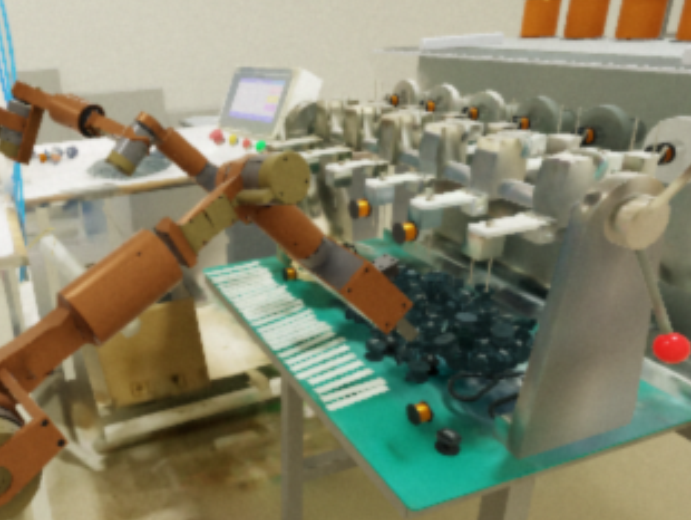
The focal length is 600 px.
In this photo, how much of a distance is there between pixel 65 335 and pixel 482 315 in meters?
0.693

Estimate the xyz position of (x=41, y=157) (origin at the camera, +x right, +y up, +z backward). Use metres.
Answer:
(-0.865, 0.296, -1.591)

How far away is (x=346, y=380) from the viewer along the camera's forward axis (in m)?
0.883

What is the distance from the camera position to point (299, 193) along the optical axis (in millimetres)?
551

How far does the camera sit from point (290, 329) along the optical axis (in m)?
1.018

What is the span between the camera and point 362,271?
62.4 cm

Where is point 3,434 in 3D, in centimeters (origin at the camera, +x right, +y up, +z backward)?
(-20.2, -10.4, -32.1)

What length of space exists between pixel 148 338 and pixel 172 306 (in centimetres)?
11.8

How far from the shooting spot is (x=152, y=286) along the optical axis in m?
0.484

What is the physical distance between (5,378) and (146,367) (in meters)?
1.369

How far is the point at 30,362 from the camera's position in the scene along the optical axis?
0.433 metres

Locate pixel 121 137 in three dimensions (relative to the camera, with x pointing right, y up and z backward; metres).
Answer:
(-0.355, 0.195, -0.910)

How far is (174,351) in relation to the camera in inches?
68.31

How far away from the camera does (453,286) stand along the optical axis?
1.133m

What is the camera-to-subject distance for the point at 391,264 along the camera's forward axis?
72.6cm
